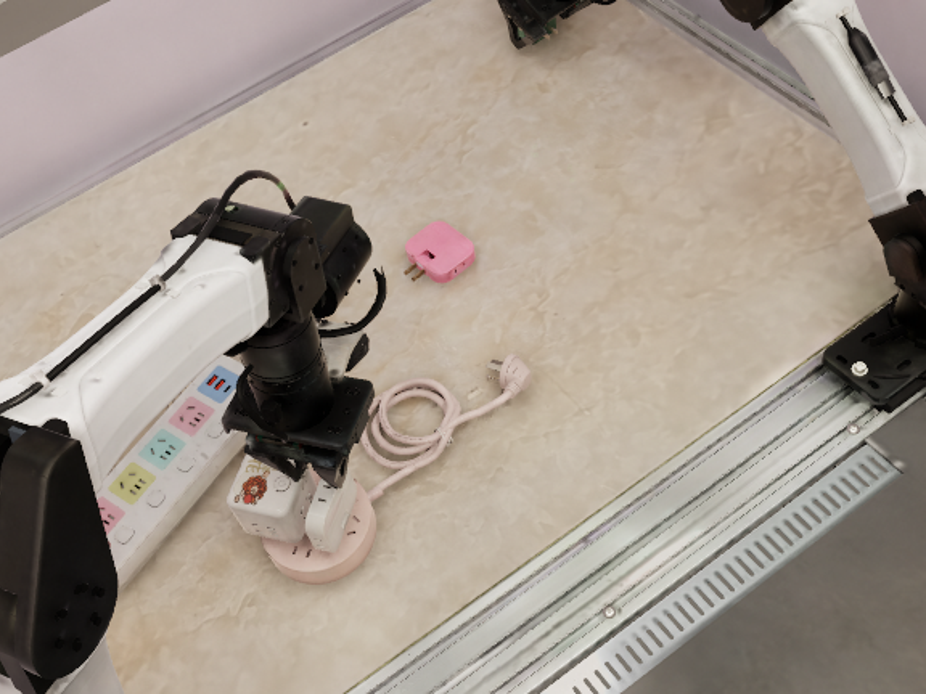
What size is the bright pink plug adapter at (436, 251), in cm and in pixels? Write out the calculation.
True size ≈ 7.5 cm
Edge pixels: (405, 250), (475, 254)
Size in the image = sqrt((475 - 405)^2 + (254 - 250)^2) = 70 px
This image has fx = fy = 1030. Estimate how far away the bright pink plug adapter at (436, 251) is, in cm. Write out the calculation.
Depth = focal length * true size / size in the image = 1030 * 7.5 / 70 = 110.4 cm
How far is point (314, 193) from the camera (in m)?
1.186
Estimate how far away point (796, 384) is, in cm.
96.2
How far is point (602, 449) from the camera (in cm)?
94.5
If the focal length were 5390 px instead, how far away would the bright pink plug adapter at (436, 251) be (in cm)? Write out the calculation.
Depth = focal length * true size / size in the image = 5390 * 7.5 / 70 = 577.5 cm
